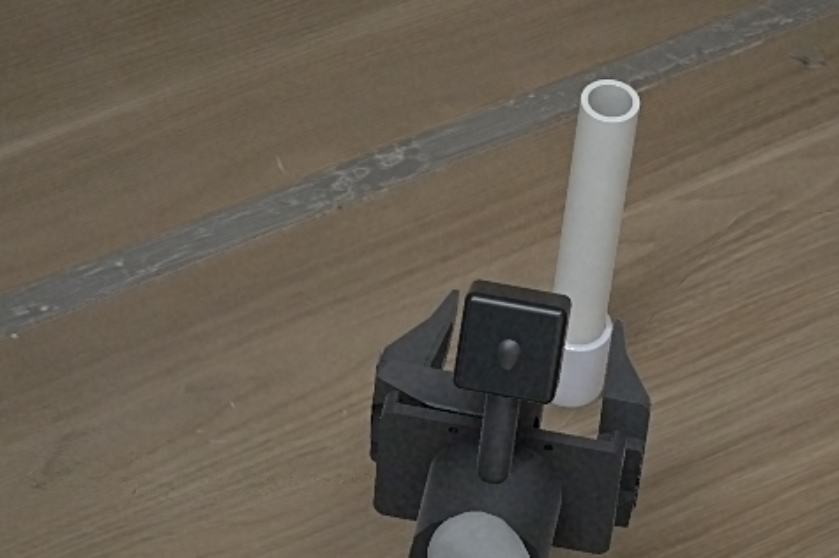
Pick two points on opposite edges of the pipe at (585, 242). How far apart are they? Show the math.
Physical span ≈ 2.6 cm
Endpoints: (560, 240), (616, 246)
Span in pixels = sqrt((616 - 560)^2 + (246 - 240)^2) = 56 px
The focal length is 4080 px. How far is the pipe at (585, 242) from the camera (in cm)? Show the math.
Distance = focal length * physical span / span in pixels = 4080 * 2.6 / 56 = 189.4 cm
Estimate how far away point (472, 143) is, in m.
2.019
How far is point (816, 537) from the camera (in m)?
1.879
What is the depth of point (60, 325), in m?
1.917
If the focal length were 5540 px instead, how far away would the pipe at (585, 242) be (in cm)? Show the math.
Distance = focal length * physical span / span in pixels = 5540 * 2.6 / 56 = 257.2 cm
